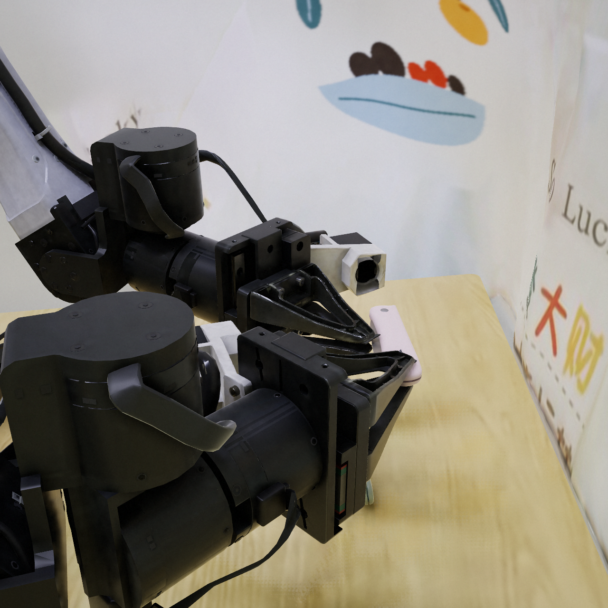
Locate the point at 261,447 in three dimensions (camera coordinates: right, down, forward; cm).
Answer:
(-1.9, 6.5, 33.7)

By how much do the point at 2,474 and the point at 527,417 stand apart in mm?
467

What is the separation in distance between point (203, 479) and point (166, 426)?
0.206ft

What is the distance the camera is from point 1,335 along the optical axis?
0.831m

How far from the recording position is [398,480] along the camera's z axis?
601 millimetres

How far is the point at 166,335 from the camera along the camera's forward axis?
0.273 m

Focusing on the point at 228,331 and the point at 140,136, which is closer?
the point at 228,331

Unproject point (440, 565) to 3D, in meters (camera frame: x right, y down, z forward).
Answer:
(0.095, 0.182, 0.520)

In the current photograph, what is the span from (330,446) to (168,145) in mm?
254

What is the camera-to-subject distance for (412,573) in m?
0.517

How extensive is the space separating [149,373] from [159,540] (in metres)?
0.077

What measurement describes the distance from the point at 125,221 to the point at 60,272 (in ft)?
0.208

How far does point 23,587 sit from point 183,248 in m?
0.294

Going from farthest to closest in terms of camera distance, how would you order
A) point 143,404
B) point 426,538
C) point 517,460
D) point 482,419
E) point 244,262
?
point 482,419 → point 517,460 → point 426,538 → point 244,262 → point 143,404

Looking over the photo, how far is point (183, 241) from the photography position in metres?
0.536

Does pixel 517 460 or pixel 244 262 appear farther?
pixel 517 460

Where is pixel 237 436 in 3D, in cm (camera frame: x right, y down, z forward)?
(-3.0, 6.0, 33.6)

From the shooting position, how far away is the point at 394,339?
1.511ft

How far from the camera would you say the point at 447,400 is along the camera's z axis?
0.689 m

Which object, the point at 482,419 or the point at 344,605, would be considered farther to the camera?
the point at 482,419

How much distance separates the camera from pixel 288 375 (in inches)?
13.96

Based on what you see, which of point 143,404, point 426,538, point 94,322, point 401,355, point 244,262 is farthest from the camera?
point 426,538

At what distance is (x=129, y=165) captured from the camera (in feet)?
1.603
